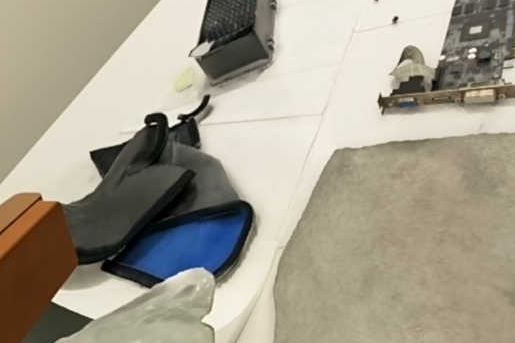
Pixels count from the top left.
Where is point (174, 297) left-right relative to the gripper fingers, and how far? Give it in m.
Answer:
left by 0.069 m
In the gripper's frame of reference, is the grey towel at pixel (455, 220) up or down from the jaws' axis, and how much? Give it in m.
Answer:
down by 0.111 m
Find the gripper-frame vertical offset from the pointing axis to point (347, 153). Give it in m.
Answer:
down by 0.103 m
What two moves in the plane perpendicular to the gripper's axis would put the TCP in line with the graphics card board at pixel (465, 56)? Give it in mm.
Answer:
right by 153 mm / down by 36 mm
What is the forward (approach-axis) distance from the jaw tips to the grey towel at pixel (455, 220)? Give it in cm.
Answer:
19.3 cm
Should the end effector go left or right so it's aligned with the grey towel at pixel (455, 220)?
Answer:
right
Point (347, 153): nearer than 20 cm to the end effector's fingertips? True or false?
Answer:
false
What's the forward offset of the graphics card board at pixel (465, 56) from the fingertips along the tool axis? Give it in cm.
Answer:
36.0 cm
